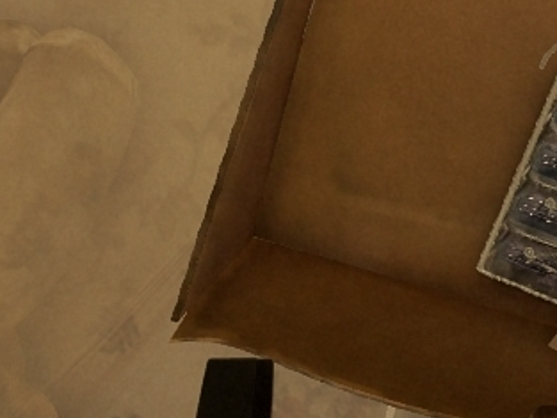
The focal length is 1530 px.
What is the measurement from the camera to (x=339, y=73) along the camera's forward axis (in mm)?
494

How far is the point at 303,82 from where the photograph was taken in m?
0.50

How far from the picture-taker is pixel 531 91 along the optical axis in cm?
48.3

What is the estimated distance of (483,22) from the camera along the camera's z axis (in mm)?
481

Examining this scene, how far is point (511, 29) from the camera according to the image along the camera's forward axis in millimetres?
480

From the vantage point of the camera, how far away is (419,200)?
49.9 centimetres
